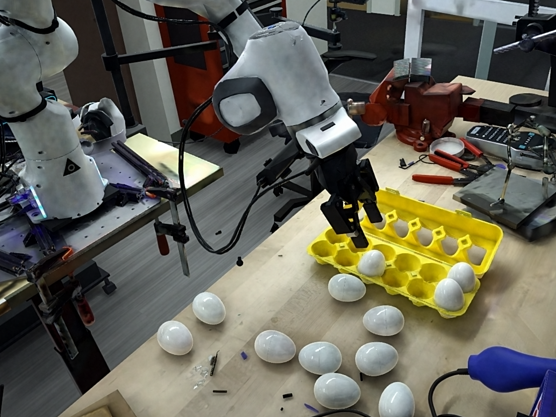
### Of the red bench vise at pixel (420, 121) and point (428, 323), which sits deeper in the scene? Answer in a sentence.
The red bench vise at pixel (420, 121) is further away.

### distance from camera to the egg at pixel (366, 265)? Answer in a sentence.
I'd say 799 millimetres.

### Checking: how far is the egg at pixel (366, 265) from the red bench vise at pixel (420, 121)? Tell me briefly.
Roughly 550 millimetres.

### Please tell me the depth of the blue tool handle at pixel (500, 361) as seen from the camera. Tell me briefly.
593 millimetres, roughly.

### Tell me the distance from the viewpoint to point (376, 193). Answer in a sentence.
The depth is 950 millimetres.

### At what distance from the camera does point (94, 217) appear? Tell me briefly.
About 1085 millimetres.

